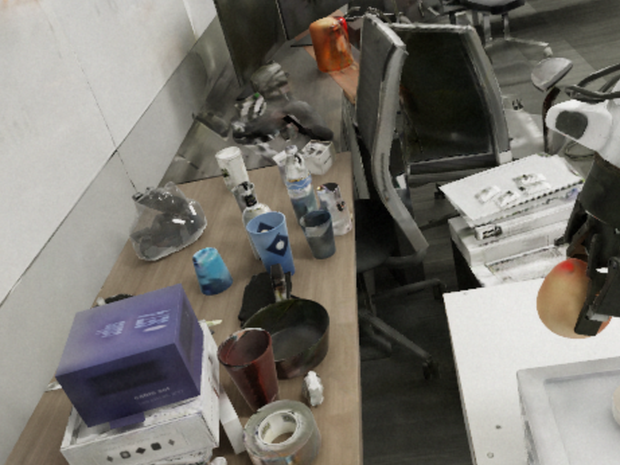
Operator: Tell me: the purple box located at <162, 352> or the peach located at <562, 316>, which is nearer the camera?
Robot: The peach, it seems.
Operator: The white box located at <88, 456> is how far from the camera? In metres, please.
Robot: The white box located at <88, 456> sits about 0.94 m away.
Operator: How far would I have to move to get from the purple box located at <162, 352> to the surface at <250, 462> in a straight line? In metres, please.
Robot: approx 0.25 m
